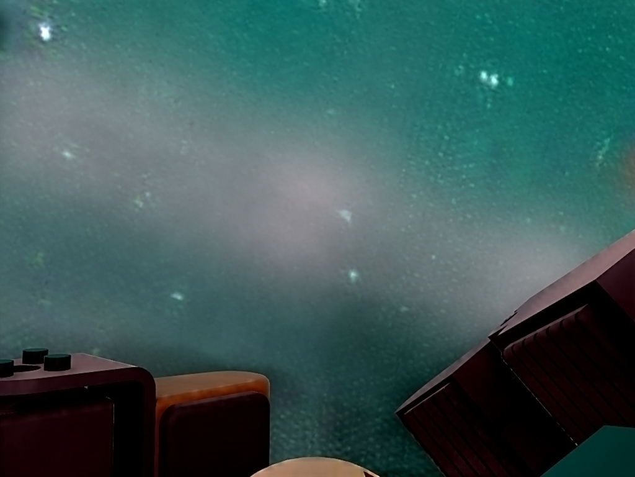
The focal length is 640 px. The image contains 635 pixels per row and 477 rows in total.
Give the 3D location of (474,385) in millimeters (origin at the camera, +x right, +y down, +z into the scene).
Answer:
(27, 26, 113)

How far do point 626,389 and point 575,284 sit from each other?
0.046 feet

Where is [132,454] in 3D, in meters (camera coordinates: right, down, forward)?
(-0.029, 0.034, 0.103)

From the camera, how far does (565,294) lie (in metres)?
0.08

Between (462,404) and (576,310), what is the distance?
4.0 centimetres

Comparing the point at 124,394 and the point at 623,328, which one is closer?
the point at 623,328

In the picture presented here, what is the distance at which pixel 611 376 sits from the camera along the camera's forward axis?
0.08 meters

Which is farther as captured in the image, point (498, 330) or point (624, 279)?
point (498, 330)

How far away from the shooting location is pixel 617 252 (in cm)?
7.9

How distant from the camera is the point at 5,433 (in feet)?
0.28

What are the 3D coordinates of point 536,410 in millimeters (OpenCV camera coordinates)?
(38, 29, 111)

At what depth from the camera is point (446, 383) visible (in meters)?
0.12

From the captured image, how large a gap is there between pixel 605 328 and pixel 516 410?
0.05 metres

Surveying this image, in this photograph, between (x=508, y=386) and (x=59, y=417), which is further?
(x=508, y=386)

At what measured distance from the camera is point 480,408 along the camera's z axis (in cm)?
11.2

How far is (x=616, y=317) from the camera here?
7.3 cm

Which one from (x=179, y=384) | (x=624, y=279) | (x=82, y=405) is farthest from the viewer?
(x=179, y=384)

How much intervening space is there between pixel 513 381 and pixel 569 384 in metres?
0.03

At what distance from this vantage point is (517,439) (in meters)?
0.11

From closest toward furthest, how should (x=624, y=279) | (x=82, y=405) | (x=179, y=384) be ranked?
1. (x=624, y=279)
2. (x=82, y=405)
3. (x=179, y=384)

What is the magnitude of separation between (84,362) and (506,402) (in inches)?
2.80

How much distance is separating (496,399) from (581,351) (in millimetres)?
36

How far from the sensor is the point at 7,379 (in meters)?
0.09
